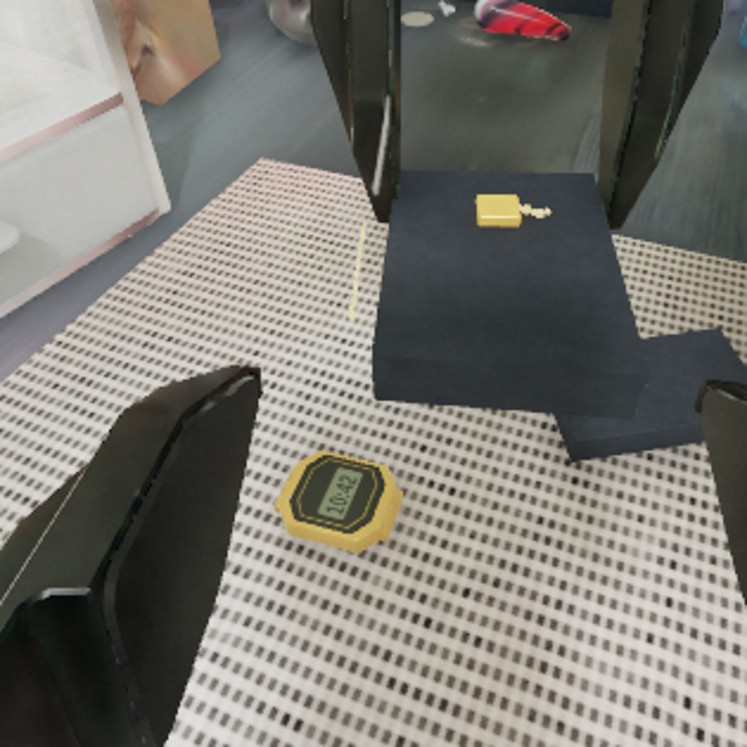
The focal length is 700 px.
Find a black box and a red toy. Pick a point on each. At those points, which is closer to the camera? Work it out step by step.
Black box: pixel (553, 314), depth ≈ 12.6 cm
Red toy: pixel (508, 20), depth ≈ 51.8 cm
Comparison: 12.6 < 51.8
Answer: black box
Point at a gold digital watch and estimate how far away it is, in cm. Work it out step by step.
Pixel: (371, 499)
Edge pixels: (282, 487), (397, 515)
Apparent span = √((397 − 282)² + (515 − 487)²) = 118 px
Real span ≈ 4.0 cm
Depth = focal length × real span ÷ apparent span = 700 × 4.0 ÷ 118 = 23.7 cm
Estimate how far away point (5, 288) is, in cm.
29.9
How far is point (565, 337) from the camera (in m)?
0.122
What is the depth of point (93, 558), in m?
0.061
